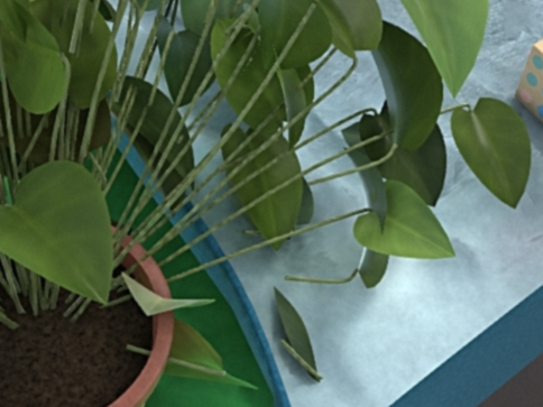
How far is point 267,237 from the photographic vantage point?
691 millimetres

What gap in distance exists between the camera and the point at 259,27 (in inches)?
24.95

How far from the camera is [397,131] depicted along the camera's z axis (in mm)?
676

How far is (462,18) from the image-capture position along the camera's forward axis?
0.548m

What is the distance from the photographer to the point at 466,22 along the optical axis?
54.9 centimetres

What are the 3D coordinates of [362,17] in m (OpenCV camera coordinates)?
(0.050, -0.102, 0.623)

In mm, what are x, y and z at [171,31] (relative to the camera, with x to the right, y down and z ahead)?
(-59, -101, 677)

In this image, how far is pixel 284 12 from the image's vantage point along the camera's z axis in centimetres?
59.8

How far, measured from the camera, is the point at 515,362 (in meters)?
0.858

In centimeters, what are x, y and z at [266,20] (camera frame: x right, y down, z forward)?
(-0.3, -10.0, 62.5)

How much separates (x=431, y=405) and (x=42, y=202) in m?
0.316

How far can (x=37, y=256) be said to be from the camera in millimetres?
543

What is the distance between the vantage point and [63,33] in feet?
1.935
